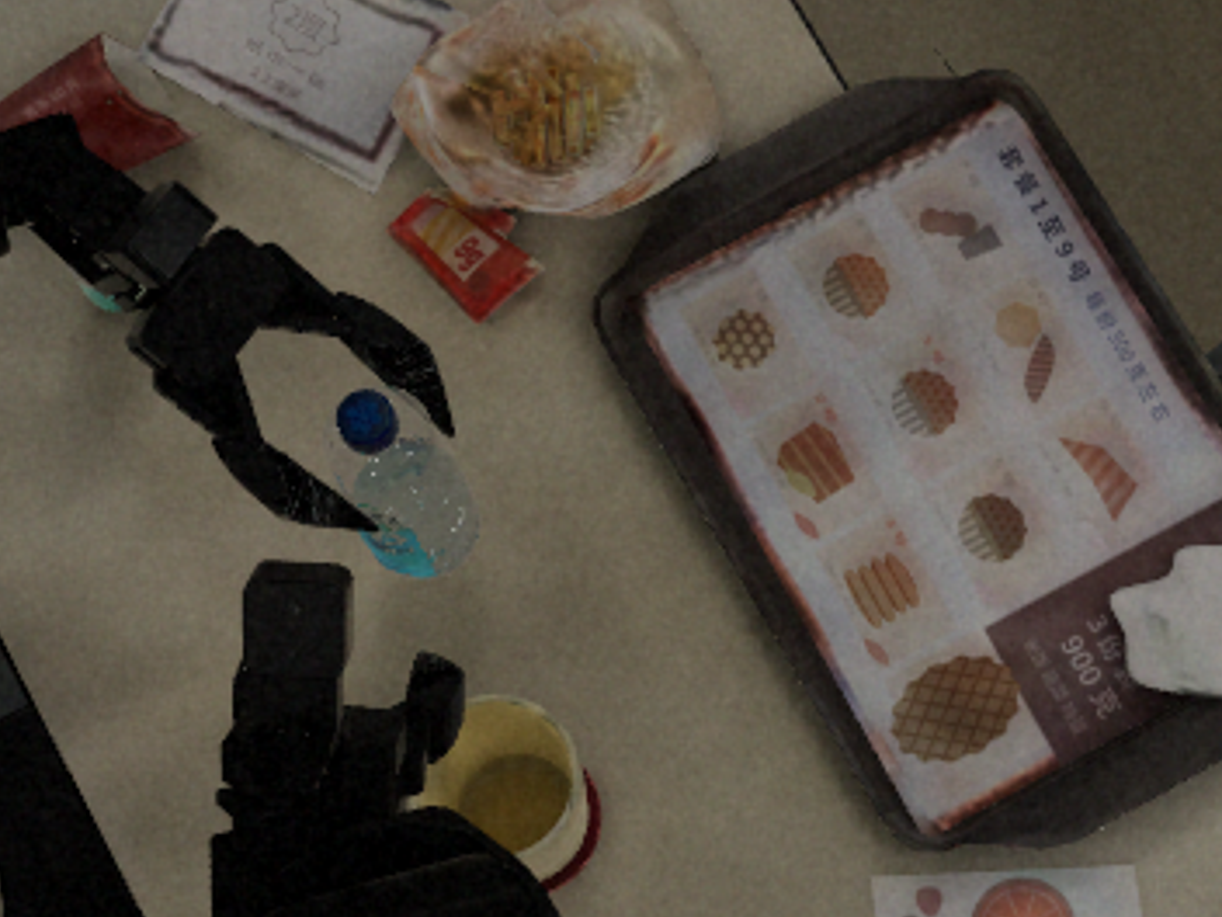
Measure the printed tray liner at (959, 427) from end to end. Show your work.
True size ≈ 36.4 cm
Edge pixels: (828, 191), (1127, 729)
Size in the image = √((1127 − 828)² + (729 − 191)²) = 616 px
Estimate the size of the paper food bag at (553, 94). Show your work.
True size ≈ 14.7 cm
Edge pixels: (496, 3), (624, 207)
Size in the image = √((624 − 496)² + (207 − 3)²) = 241 px
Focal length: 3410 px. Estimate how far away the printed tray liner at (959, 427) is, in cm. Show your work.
Distance from the camera = focal length × true size / size in the image = 3410 × 36.4 / 616 = 201.5 cm
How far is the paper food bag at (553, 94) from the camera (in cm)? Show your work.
Distance from the camera = focal length × true size / size in the image = 3410 × 14.7 / 241 = 208.0 cm
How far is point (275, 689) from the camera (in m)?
1.535
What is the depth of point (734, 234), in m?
1.999
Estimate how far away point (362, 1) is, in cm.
206.0
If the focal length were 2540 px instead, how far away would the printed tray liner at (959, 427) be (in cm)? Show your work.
Distance from the camera = focal length × true size / size in the image = 2540 × 36.4 / 616 = 150.1 cm
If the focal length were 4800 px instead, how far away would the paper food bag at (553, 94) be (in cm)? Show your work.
Distance from the camera = focal length × true size / size in the image = 4800 × 14.7 / 241 = 292.8 cm
